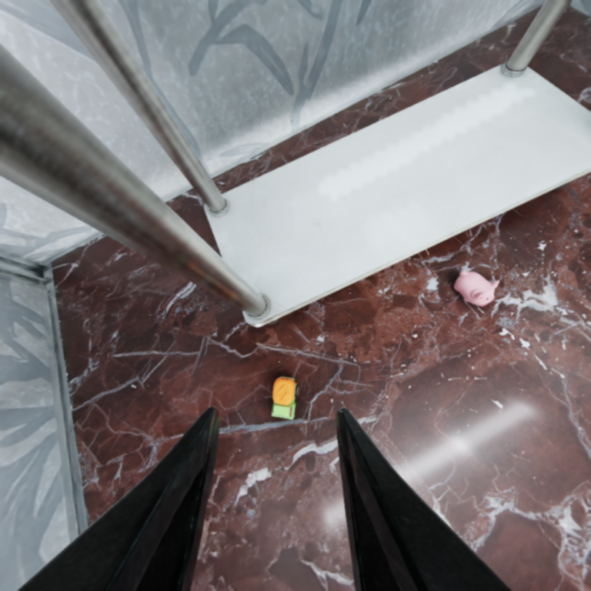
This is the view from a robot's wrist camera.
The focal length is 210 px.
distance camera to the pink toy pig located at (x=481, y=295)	10.1 inches
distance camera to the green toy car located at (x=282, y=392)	9.8 inches
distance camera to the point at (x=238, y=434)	10.9 inches
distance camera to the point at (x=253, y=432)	10.8 inches
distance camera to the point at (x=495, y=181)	10.2 inches
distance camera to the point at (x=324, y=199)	11.1 inches
